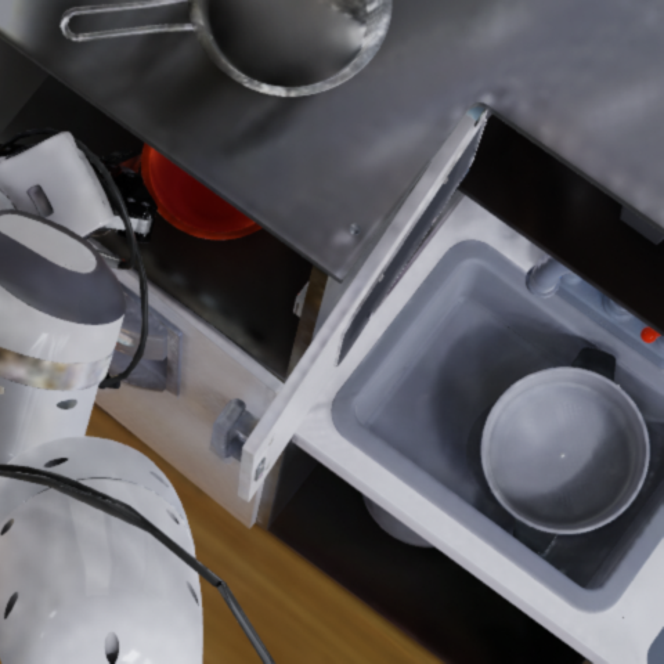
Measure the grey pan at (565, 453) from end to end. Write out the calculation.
Real size ~ 12.6 cm
Endpoints: (488, 487), (641, 413)
Size in the image = sqrt((641 - 488)**2 + (487 - 413)**2) = 170 px
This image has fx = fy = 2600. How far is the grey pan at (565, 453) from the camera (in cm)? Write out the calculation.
Depth = focal length * real size / size in the image = 2600 * 12.6 / 170 = 192.7 cm
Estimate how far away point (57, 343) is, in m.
1.509
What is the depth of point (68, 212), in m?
1.608
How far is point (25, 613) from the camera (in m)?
1.248
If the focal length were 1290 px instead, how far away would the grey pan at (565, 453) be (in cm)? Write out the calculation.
Depth = focal length * real size / size in the image = 1290 * 12.6 / 170 = 95.6 cm
